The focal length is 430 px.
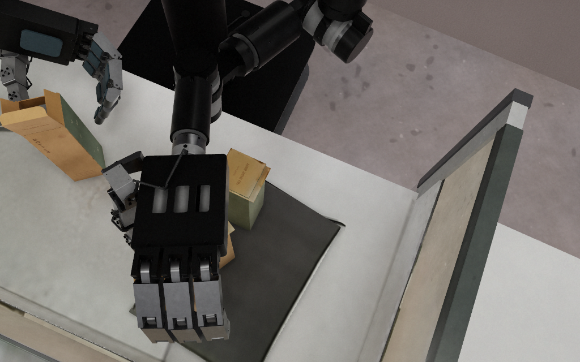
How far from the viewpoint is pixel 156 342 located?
1.726ft

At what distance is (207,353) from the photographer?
775 millimetres

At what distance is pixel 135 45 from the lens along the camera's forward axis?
138.5cm

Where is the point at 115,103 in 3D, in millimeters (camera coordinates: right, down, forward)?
(-308, -138, 768)

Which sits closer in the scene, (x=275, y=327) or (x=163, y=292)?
(x=163, y=292)

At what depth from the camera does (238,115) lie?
52.24 inches

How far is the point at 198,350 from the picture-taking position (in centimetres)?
77.6

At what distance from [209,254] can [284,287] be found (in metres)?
0.385

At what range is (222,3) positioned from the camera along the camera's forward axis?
107.8 centimetres

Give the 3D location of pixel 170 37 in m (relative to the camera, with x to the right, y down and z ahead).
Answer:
(-0.385, -0.464, 1.404)

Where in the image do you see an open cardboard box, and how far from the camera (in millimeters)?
(51, 129), 680 millimeters

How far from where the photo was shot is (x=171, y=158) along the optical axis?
52.8cm

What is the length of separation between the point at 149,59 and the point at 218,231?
1058 millimetres

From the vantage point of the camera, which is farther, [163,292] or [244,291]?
[244,291]

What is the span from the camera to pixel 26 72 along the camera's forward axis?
795 millimetres

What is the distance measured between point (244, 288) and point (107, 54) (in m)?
0.487

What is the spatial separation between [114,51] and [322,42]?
365 millimetres

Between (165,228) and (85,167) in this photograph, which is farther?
(85,167)
